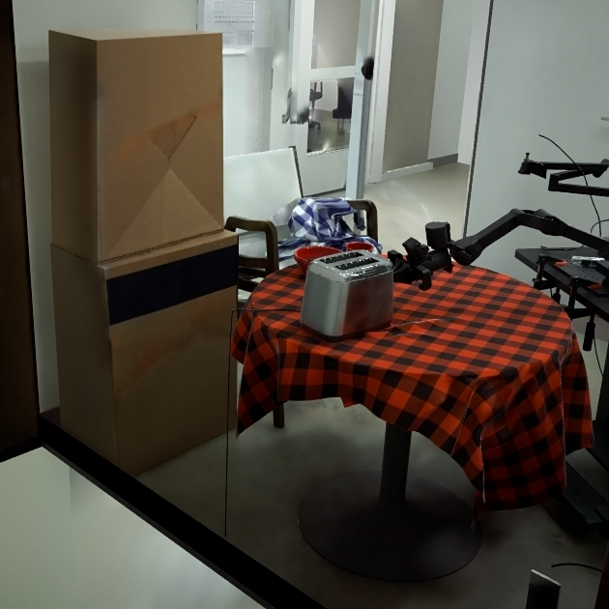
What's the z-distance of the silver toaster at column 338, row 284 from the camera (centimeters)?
221
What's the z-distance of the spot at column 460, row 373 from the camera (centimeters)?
213
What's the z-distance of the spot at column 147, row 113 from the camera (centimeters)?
266
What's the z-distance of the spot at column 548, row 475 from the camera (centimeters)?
231
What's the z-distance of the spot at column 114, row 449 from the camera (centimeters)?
290
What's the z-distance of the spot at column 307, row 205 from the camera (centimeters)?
355
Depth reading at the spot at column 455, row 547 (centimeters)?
267
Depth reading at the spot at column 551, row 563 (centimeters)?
267
